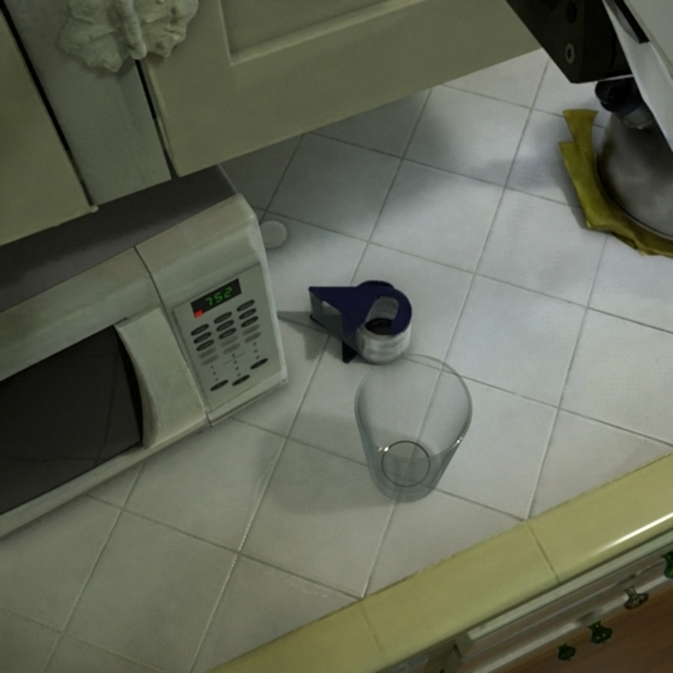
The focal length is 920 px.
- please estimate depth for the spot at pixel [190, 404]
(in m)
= 0.694
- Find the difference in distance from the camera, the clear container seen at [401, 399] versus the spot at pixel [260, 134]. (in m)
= 0.228
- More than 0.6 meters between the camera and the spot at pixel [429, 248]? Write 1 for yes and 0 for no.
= 1
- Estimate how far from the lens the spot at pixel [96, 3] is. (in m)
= 0.399
